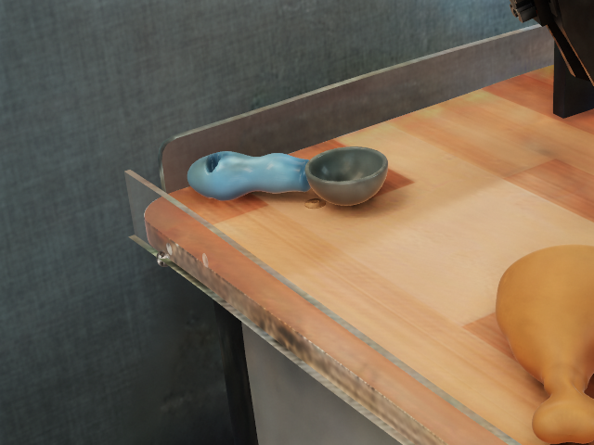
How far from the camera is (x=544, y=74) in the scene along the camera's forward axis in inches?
27.12

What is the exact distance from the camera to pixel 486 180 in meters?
0.583

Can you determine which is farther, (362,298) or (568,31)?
(362,298)

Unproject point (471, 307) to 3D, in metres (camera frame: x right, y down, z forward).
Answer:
(0.064, 0.031, 0.488)

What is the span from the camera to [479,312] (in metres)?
0.484

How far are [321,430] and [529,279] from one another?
0.127 m

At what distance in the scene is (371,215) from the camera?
0.563 meters

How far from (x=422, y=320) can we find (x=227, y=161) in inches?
5.48

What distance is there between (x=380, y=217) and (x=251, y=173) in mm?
61

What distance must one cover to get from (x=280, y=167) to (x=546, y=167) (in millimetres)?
118

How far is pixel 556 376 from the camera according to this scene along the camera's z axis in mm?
415

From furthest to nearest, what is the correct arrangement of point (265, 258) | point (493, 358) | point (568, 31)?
point (265, 258)
point (493, 358)
point (568, 31)

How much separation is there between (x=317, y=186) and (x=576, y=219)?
0.107 meters

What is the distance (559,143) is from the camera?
61.1 cm

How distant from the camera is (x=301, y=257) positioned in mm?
535

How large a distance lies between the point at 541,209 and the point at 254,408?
0.152 metres

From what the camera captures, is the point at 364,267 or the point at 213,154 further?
the point at 213,154

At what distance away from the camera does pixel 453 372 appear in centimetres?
45.1

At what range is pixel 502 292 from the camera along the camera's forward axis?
17.81 inches

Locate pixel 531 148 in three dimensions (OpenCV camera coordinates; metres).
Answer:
(0.107, -0.034, 0.608)

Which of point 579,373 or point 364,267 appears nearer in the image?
point 579,373

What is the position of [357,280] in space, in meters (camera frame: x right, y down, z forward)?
(0.023, 0.022, 0.514)

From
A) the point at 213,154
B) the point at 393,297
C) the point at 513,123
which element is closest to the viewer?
the point at 393,297
